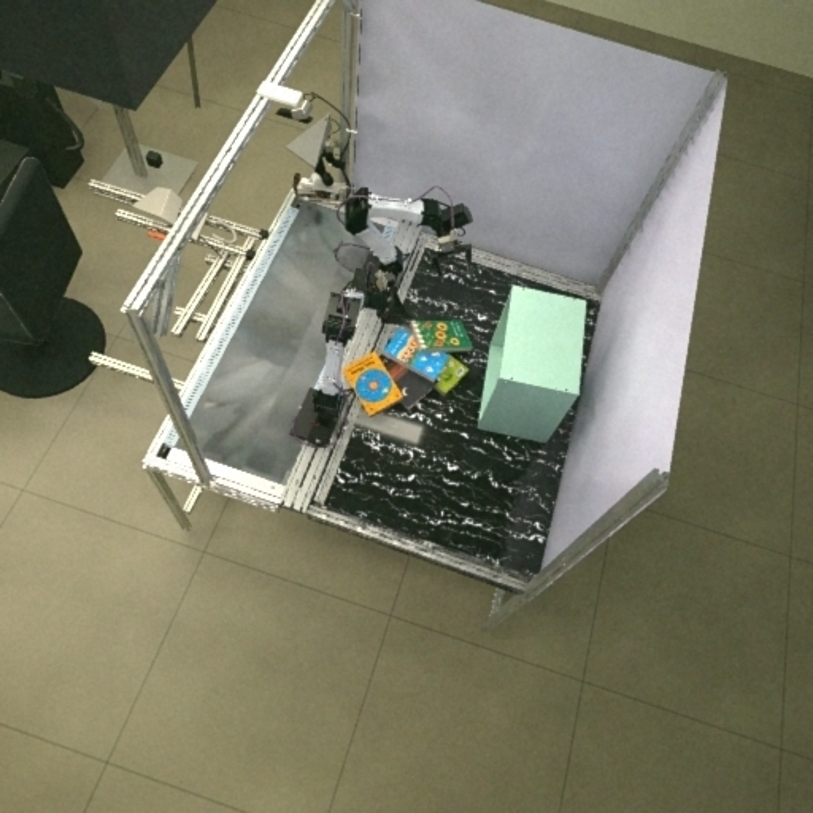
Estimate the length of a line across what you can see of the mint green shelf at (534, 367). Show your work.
Actual size ~ 48.5 cm
Edge pixels: (520, 437), (549, 293)
Size in the image = sqrt((549 - 520)**2 + (437 - 293)**2) = 147 px
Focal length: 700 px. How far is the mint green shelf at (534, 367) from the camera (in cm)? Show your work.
Distance from the camera = focal length * actual size / size in the image = 700 * 48.5 / 147 = 231.0 cm
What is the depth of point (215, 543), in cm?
286.5
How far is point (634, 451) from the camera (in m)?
1.60
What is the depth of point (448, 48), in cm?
207.5
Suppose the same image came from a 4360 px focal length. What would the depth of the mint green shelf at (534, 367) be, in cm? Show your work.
Distance from the camera = focal length * actual size / size in the image = 4360 * 48.5 / 147 = 1438.5 cm
